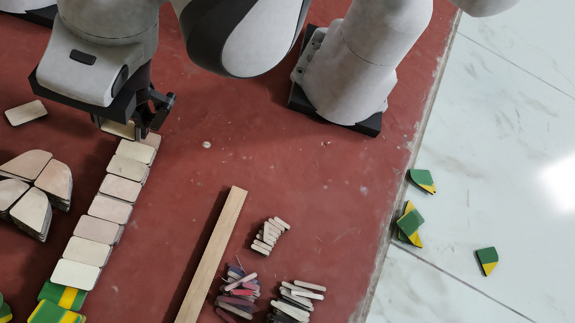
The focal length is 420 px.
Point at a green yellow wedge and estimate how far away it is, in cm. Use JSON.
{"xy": [487, 260], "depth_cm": 72.0}
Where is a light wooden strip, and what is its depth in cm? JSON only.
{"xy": [211, 262], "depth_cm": 57.0}
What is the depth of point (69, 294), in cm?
49.6
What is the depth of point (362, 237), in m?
0.667
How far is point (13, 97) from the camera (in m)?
0.612
